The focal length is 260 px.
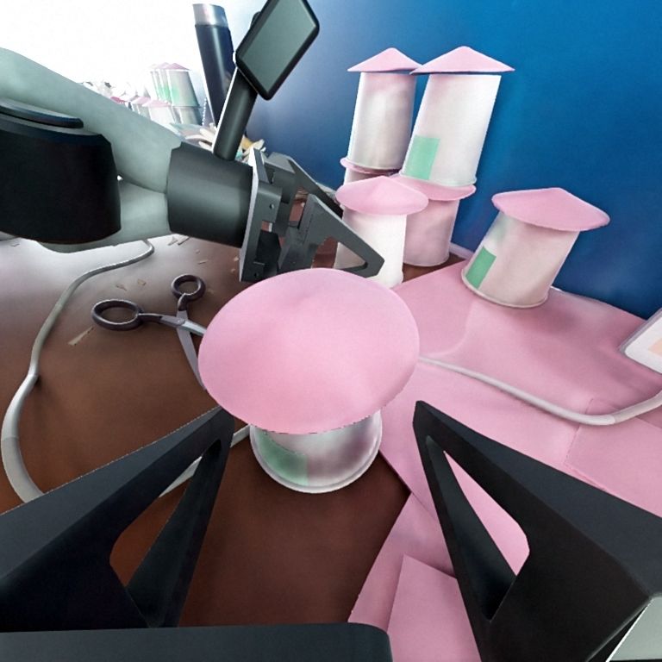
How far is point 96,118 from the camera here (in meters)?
0.12

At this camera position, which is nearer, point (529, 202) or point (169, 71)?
point (529, 202)

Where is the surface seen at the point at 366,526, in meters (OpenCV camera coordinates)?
(0.016, 0.086, 0.113)

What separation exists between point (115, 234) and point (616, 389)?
1.054 feet

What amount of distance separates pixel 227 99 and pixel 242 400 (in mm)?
170

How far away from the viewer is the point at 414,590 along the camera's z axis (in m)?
0.09

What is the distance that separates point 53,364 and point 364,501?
0.704ft

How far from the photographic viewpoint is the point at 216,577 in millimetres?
101

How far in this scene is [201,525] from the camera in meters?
0.09

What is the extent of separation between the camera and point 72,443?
0.14 meters

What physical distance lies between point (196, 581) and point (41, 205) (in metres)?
0.17

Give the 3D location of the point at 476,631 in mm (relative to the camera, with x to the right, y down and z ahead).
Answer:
(40, 83, 71)

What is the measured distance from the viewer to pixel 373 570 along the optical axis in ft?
0.33

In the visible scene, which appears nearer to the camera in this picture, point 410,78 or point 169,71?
point 410,78

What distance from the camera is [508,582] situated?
0.240 ft

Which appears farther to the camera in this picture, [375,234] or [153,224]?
[375,234]

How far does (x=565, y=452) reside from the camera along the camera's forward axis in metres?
0.13
